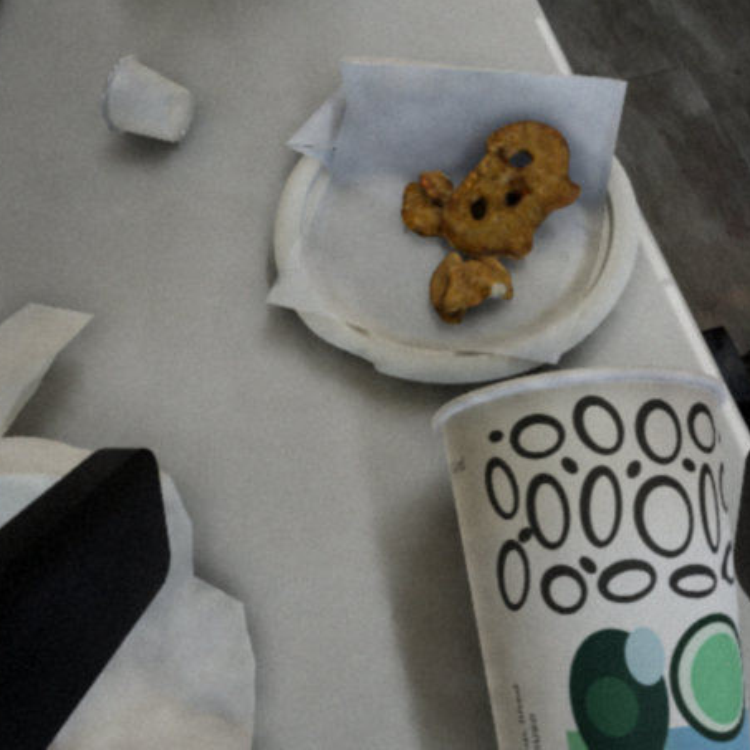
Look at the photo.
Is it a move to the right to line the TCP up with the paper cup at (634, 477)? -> Yes
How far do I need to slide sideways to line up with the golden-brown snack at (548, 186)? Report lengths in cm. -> Right by 4.0 cm
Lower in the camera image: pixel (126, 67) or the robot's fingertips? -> The robot's fingertips
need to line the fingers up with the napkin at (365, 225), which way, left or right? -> Left
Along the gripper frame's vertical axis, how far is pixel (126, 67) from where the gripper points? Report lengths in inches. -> Up by 3.6 in
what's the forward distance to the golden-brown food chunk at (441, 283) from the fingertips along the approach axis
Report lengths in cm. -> 15.8 cm
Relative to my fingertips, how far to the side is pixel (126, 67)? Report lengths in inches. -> Left by 5.8 in
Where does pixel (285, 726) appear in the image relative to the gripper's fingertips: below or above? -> Below
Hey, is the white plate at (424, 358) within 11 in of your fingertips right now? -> Yes
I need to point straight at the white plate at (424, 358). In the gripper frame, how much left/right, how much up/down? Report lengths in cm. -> Left by 0.9 cm, down by 2.0 cm
